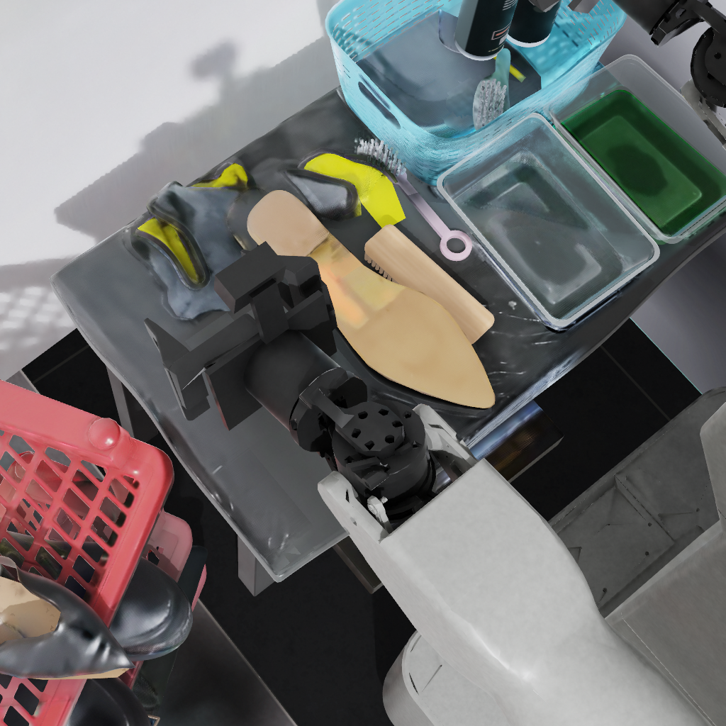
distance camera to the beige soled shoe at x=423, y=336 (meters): 1.135
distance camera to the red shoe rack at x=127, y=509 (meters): 1.103
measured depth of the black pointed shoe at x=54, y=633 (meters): 1.011
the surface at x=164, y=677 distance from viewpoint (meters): 1.375
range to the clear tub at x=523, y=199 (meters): 1.240
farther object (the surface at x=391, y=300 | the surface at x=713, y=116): surface at x=391, y=300
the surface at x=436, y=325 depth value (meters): 1.140
